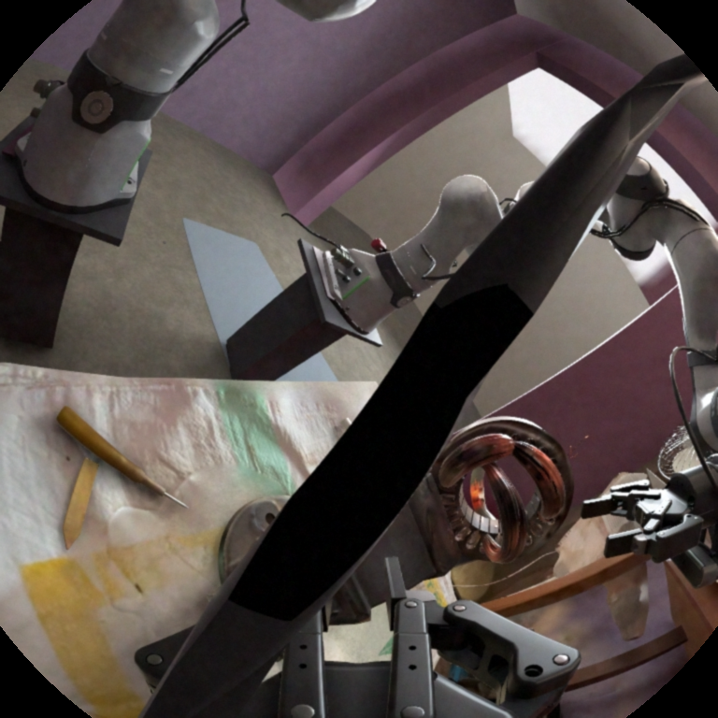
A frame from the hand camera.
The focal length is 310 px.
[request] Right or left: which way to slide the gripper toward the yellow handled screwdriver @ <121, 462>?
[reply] Left
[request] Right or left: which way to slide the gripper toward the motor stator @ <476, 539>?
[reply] Right
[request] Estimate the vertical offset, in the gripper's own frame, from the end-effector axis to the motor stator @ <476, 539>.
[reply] Down: 53 mm
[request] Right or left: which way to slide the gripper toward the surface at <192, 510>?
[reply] Left
